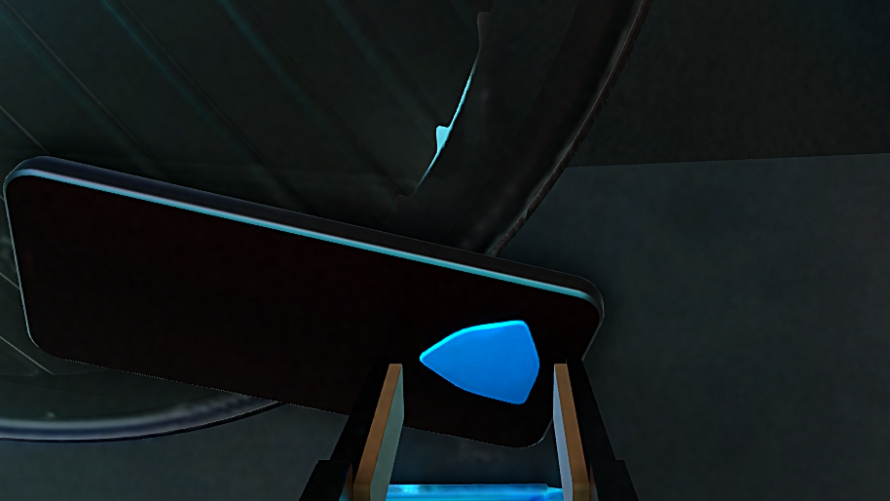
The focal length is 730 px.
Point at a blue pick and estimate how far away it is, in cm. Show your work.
Pixel: (501, 371)
Edges: (438, 342), (539, 367)
Size in pixels = sqrt((539 - 438)**2 + (367 - 342)**2) = 104 px
Physical size ~ 2.6 cm
Distance = focal length * physical size / size in pixels = 730 * 2.6 / 104 = 18.2 cm
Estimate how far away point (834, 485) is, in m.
0.227
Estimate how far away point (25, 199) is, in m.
0.163
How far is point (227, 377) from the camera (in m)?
0.196
